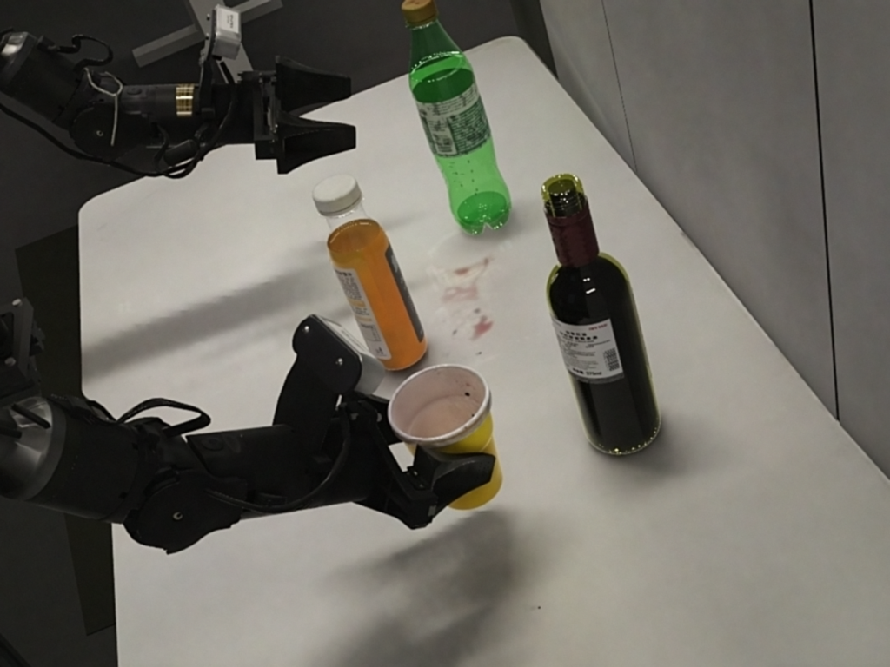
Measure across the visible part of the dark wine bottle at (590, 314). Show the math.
Physical span ≈ 6.0 cm
Edge pixels: (552, 324), (635, 303)
Apparent span = √((635 - 552)² + (324 - 303)²) = 86 px
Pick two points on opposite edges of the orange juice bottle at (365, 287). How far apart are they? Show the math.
Physical span ≈ 5.3 cm
Edge pixels: (345, 296), (401, 273)
Apparent span = √((401 - 345)² + (296 - 273)²) = 61 px
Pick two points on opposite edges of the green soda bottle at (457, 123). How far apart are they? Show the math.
Physical span ≈ 6.1 cm
Edge pixels: (425, 135), (486, 114)
Apparent span = √((486 - 425)² + (135 - 114)²) = 65 px
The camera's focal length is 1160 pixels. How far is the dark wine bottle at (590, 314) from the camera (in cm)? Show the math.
Distance from the camera = focal length · physical span / apparent span = 1160 · 6.0 / 86 = 80.9 cm
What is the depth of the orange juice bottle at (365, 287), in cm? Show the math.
Distance from the camera = focal length · physical span / apparent span = 1160 · 5.3 / 61 = 100.8 cm
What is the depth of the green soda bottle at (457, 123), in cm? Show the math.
Distance from the camera = focal length · physical span / apparent span = 1160 · 6.1 / 65 = 108.9 cm
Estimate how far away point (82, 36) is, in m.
1.03
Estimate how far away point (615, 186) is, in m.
1.17
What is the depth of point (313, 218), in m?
1.28
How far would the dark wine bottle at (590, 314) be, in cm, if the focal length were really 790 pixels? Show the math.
Distance from the camera = focal length · physical span / apparent span = 790 · 6.0 / 86 = 55.1 cm
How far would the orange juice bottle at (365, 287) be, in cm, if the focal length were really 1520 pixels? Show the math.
Distance from the camera = focal length · physical span / apparent span = 1520 · 5.3 / 61 = 132.1 cm
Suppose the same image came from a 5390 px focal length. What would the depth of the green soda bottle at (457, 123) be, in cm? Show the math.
Distance from the camera = focal length · physical span / apparent span = 5390 · 6.1 / 65 = 505.8 cm
